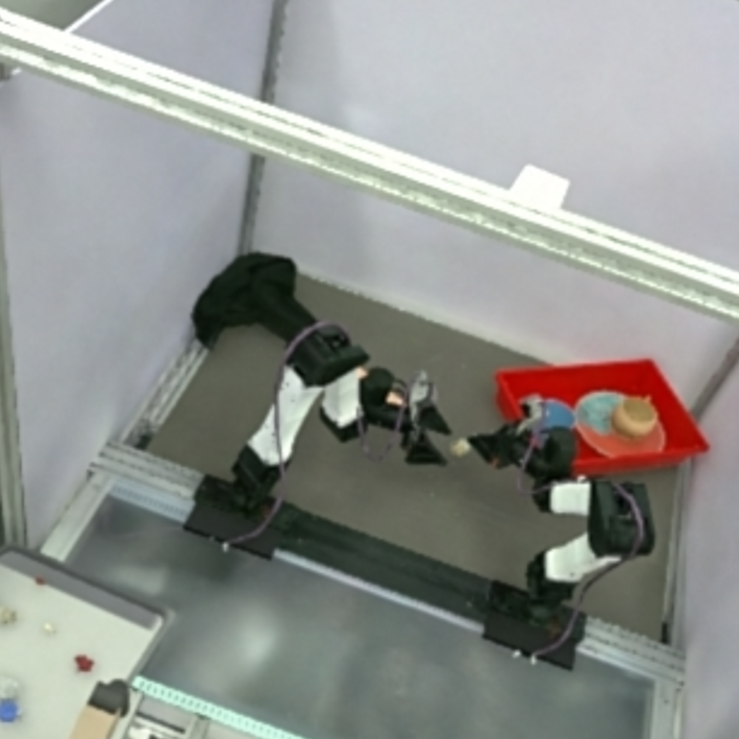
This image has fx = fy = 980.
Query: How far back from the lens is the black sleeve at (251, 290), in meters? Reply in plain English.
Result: The camera is separated from the black sleeve at (251, 290) by 2.32 metres.
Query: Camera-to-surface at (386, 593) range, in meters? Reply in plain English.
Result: The depth of the surface at (386, 593) is 1.86 metres.
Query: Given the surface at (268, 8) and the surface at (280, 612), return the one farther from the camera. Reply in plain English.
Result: Between the surface at (268, 8) and the surface at (280, 612), the more distant from the lens is the surface at (268, 8).
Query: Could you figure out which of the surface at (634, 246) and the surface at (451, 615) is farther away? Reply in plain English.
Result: In this photo, of the surface at (634, 246) and the surface at (451, 615), the more distant one is the surface at (451, 615).
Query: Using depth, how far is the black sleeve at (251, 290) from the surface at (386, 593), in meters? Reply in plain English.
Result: The segment joining the black sleeve at (251, 290) and the surface at (386, 593) has a length of 0.83 metres.
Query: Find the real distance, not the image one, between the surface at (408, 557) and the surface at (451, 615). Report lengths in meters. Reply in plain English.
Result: The estimated distance from the surface at (451, 615) to the surface at (408, 557) is 0.15 metres.
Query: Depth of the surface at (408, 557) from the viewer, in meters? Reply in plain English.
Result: From the viewpoint of this photo, the surface at (408, 557) is 1.94 metres away.
